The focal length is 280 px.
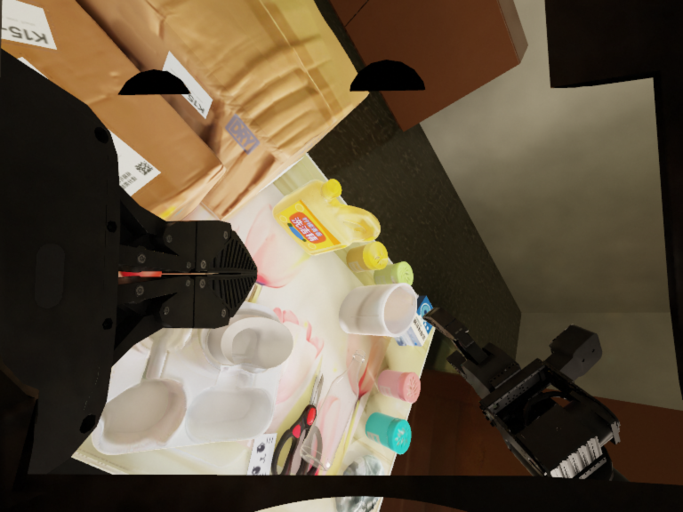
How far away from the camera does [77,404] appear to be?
0.062 metres

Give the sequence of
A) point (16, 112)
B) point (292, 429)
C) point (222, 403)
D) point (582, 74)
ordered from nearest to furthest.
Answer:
point (582, 74), point (16, 112), point (222, 403), point (292, 429)

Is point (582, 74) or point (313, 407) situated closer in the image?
point (582, 74)

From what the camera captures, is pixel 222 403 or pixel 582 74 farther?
pixel 222 403

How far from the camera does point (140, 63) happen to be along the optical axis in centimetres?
31.1

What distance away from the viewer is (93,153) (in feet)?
0.217

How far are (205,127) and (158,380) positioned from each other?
0.340 meters

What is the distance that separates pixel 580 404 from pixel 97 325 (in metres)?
0.420

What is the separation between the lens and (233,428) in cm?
42.3

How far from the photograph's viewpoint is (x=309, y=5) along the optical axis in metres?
0.381

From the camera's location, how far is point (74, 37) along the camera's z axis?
0.260 meters

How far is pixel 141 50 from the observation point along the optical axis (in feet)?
0.973

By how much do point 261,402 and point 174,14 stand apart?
0.502 metres

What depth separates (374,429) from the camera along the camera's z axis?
59.7cm

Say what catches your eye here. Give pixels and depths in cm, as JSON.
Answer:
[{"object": "teal cylindrical container", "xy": [374, 426], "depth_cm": 60.1}, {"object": "clear bottle", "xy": [311, 452], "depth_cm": 45.6}, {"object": "white container", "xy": [382, 313], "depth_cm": 52.2}, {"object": "yellow detergent bottle", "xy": [309, 214], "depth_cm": 47.8}]

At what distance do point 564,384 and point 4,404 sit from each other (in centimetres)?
44.9

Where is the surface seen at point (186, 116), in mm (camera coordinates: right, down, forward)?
(-190, -171, 343)

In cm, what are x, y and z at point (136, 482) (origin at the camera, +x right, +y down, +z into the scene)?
(-1.1, 1.2, 1.5)
